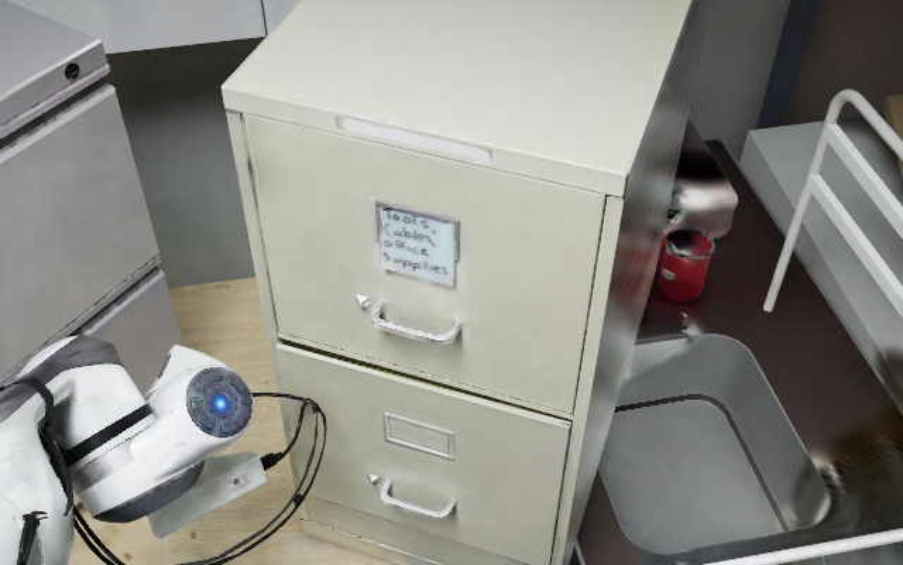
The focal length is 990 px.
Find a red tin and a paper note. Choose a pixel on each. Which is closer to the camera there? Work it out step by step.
Red tin: at (685, 263), depth ~ 174.0 cm
Paper note: at (428, 252), depth ~ 96.0 cm
Compare the depths: 96.0 < 174.0
Closer to the camera: paper note
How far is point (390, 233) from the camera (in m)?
0.963
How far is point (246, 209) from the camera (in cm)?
101.6
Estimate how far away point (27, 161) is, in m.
1.116
